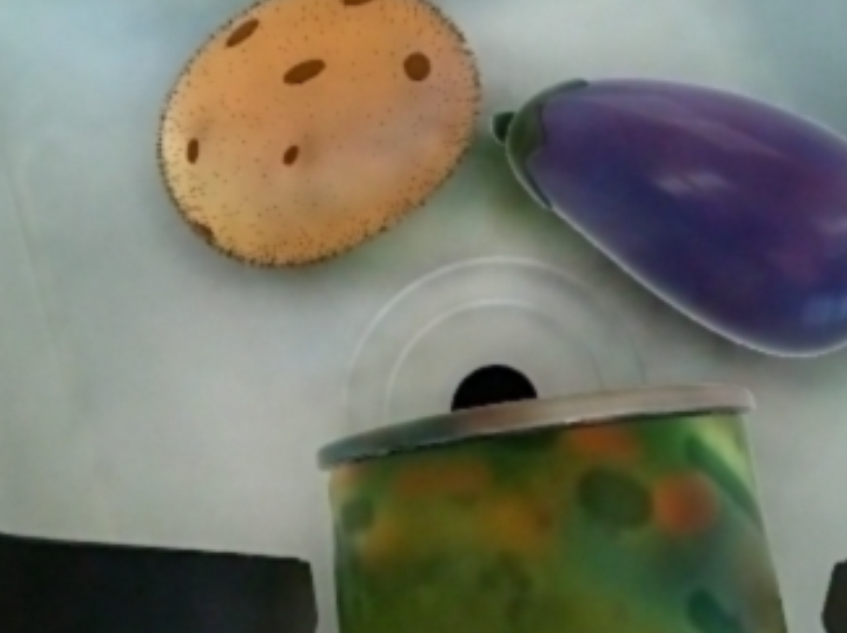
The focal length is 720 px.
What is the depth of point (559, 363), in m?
0.148
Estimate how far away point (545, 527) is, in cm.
7.8
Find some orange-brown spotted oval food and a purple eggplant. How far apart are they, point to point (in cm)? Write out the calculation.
Orange-brown spotted oval food: pixel (264, 152), depth ≈ 11.9 cm
Purple eggplant: pixel (762, 188), depth ≈ 11.1 cm
Difference across the image ≈ 7.9 cm
Depth difference = 11.9 - 11.1 = 0.8 cm
Distance = sqrt(difference across the image^2 + depth difference^2) = sqrt(7.9^2 + 0.8^2) = 7.9 cm
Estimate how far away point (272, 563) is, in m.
0.086
